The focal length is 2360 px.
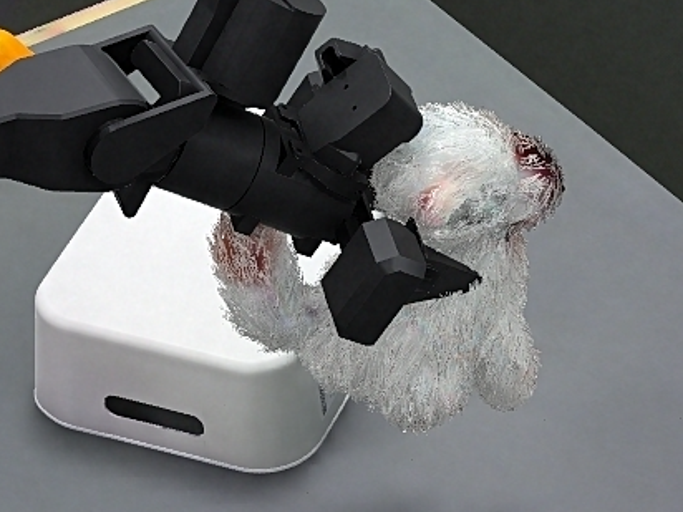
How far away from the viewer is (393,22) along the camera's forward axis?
6.431ft

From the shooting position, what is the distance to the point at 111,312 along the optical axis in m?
1.551

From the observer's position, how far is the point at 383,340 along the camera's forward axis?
135.5 centimetres

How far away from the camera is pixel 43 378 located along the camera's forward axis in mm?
1590

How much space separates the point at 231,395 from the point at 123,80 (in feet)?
1.137

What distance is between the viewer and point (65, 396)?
1582 millimetres

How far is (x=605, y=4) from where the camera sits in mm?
2928

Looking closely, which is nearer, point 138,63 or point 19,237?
point 138,63

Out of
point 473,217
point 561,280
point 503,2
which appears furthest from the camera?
point 503,2

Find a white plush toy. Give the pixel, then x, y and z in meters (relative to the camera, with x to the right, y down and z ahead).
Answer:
[509,179], at (0.094, -0.043, 1.318)

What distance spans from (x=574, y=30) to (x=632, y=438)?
58.98 inches

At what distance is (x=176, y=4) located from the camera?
6.535ft

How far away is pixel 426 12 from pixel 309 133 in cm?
69.1

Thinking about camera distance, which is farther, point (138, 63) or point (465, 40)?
point (465, 40)

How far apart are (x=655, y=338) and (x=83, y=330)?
1.318ft

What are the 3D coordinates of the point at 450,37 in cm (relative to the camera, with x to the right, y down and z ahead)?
(8.9, -18.0, 194.1)

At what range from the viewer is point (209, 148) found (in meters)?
1.263

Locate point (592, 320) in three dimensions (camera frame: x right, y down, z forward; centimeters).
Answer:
(17.7, 4.6, 166.6)
